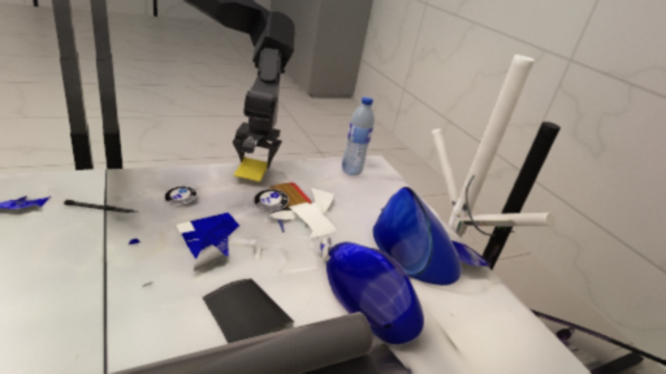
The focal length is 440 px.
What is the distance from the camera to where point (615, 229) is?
1918mm

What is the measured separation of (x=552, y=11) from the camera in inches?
83.13

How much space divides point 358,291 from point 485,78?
2078mm

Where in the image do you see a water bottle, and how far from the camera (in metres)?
[362, 116], 1.147 metres

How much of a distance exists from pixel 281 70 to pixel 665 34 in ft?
5.02

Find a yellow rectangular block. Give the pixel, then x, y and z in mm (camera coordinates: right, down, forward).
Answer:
[249,172], at (-215, -38, 1127)

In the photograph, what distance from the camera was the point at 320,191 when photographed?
1131 millimetres

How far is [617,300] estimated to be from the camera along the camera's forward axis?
193.7cm

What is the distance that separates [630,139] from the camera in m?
1.83

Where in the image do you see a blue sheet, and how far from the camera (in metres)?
[219, 233], 0.927 metres

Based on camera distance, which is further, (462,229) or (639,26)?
(639,26)

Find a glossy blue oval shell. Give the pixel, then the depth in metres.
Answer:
[364,281], 0.810 metres

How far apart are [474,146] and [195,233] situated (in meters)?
2.10

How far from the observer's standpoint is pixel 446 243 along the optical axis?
93.5cm

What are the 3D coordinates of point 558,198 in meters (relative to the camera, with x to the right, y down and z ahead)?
(1.110, 0.054, 2.159)

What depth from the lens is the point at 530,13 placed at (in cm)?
222.4

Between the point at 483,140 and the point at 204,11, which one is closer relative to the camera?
the point at 483,140

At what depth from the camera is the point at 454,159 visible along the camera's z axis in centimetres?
281.1

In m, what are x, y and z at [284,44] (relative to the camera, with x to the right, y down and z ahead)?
(-0.131, -0.383, 1.179)

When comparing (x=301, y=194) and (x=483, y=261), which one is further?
(x=301, y=194)

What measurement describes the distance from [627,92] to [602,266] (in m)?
0.77

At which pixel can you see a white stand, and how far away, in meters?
[485, 148], 1.044 meters
